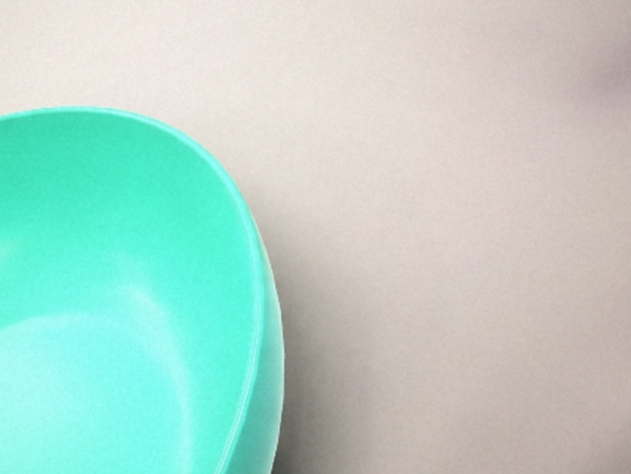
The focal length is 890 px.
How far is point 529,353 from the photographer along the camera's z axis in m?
0.163

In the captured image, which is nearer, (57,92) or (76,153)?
(76,153)

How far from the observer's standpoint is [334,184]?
21.1 cm

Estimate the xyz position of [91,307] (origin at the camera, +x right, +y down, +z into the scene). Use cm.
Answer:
(-5.2, 1.6, 20.2)

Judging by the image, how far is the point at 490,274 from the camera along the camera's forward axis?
178mm

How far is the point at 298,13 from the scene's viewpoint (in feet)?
0.874

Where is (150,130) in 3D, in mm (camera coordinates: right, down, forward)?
(-33, -22, 178)

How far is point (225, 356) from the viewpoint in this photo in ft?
0.567

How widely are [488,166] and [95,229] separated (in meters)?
0.091

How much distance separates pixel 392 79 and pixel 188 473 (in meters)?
0.116

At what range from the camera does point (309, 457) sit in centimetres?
16.3

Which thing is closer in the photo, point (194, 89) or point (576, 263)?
point (576, 263)

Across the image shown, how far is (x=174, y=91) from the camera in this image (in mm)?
261

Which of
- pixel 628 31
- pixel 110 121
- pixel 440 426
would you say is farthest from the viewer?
pixel 628 31

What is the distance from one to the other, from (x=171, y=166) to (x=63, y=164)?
3.5 cm

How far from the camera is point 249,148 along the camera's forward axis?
0.756 ft

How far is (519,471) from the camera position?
0.149 meters

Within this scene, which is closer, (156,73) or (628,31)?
(628,31)

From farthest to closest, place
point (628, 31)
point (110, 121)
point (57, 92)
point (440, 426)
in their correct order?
point (57, 92) > point (628, 31) > point (110, 121) > point (440, 426)

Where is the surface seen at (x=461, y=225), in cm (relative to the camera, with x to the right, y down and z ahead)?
(3.1, -0.2, 18.9)

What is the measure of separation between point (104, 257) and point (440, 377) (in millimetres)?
85

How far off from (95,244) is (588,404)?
0.374ft

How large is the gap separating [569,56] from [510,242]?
5.8 cm
